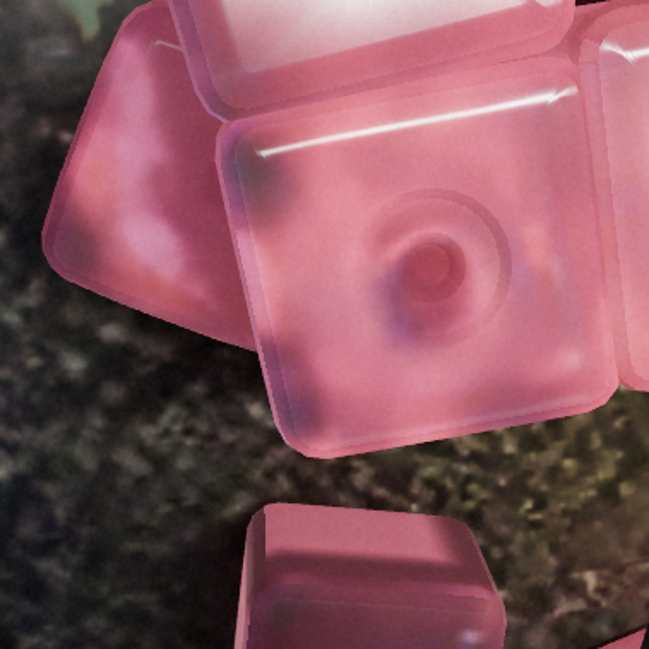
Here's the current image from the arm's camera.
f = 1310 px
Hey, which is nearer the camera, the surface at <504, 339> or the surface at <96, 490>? surface at <504, 339>
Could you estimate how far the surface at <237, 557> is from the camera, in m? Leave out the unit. 0.317
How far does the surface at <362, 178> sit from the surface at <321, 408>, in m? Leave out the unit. 0.035
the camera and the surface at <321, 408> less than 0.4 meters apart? yes
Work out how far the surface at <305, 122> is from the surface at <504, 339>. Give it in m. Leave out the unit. 0.044
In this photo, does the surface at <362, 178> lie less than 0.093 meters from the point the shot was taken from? no
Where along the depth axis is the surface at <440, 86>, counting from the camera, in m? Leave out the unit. 0.189
